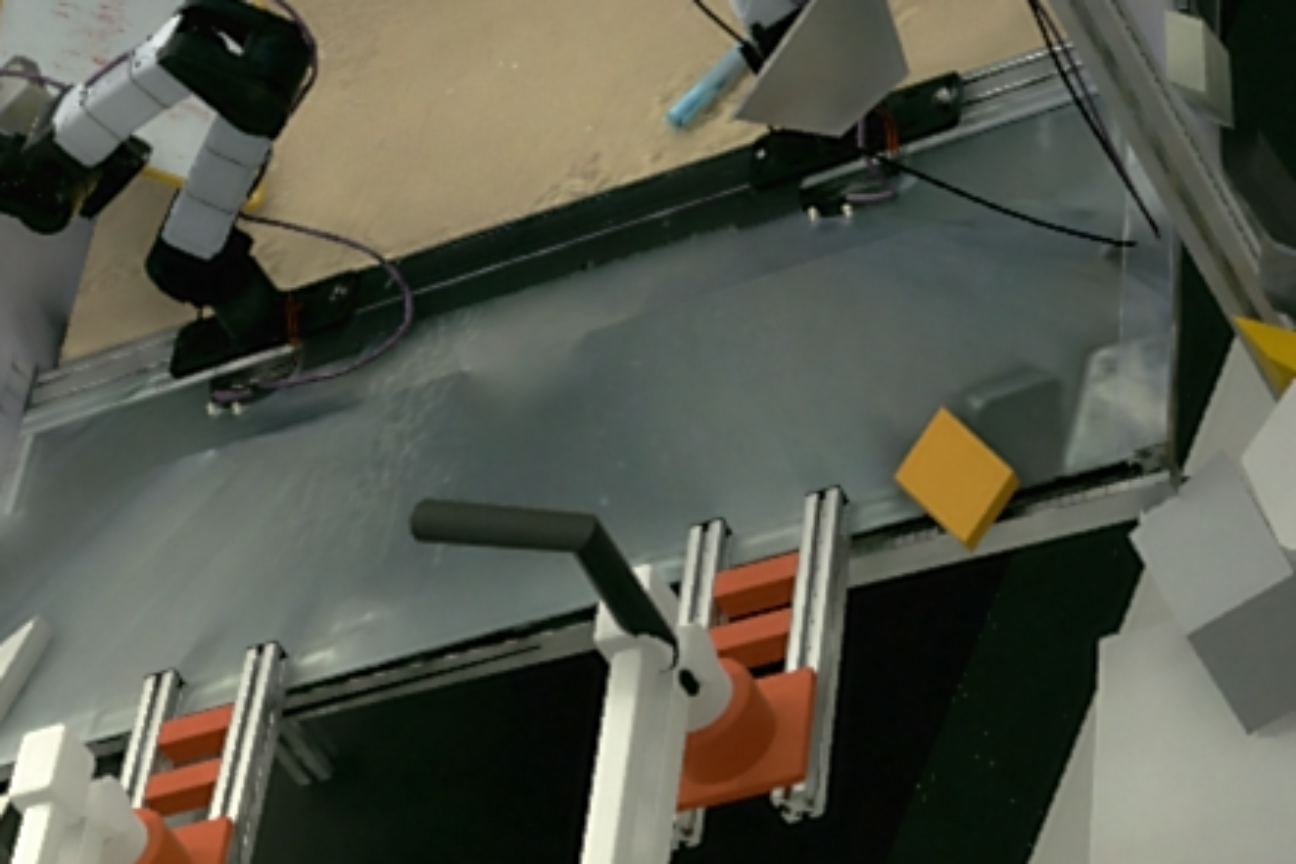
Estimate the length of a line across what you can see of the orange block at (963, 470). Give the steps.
Actual size ≈ 7.1 cm
Edges: (927, 510), (986, 446)
Size in the image = sqrt((986 - 927)^2 + (510 - 446)^2) = 87 px
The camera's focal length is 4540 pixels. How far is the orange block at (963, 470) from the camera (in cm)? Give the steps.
Depth = focal length * actual size / size in the image = 4540 * 7.1 / 87 = 370.5 cm
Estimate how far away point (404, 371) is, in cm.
408.7
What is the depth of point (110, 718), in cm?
395.9
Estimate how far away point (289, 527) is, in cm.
401.4
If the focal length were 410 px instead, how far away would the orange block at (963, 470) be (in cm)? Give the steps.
Depth = focal length * actual size / size in the image = 410 * 7.1 / 87 = 33.5 cm
